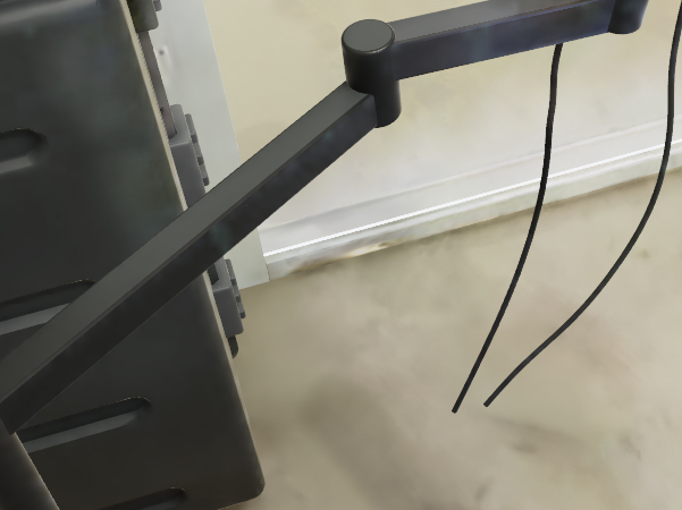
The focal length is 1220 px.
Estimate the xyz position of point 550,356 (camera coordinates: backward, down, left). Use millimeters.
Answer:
(-1832, 152, -315)

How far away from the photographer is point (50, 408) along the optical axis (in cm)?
138.4

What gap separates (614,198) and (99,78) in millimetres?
1164

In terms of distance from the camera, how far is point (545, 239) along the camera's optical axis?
6.491 ft

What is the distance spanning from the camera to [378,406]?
5.932 feet

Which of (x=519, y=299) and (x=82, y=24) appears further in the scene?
(x=519, y=299)

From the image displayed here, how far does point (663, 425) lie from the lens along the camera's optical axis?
5.697 feet

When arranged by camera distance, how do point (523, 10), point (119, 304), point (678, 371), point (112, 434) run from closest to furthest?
1. point (119, 304)
2. point (523, 10)
3. point (112, 434)
4. point (678, 371)

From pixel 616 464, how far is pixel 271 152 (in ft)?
4.000

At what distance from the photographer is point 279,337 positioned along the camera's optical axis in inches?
75.14

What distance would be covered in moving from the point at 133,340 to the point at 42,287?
0.137 meters

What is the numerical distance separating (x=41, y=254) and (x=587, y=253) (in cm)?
101.6

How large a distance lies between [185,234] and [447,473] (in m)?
1.205

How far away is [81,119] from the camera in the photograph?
109.3 centimetres

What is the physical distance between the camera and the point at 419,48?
62.2cm

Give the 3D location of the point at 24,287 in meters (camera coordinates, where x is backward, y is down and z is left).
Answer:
(-1.230, 0.032, 0.315)

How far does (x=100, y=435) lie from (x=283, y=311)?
543 mm

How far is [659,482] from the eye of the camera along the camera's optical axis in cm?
168.1

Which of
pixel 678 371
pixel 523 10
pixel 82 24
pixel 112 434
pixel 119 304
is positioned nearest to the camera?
pixel 119 304

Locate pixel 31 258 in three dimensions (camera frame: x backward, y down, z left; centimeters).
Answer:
(-120.4, 0.4, 30.2)

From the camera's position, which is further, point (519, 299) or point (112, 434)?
point (519, 299)

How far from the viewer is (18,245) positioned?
1186mm

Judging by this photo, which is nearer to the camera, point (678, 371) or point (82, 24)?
point (82, 24)
